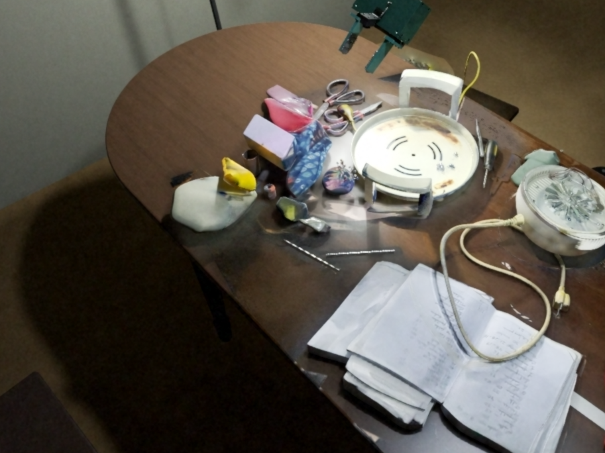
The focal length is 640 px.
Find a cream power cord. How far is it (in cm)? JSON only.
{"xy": [515, 222], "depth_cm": 125.4}
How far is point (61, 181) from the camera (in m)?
2.472
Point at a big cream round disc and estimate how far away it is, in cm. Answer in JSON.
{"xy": [369, 144], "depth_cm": 148.1}
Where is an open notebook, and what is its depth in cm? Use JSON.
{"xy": [421, 349], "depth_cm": 109.7}
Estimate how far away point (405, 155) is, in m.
1.455
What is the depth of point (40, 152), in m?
2.360
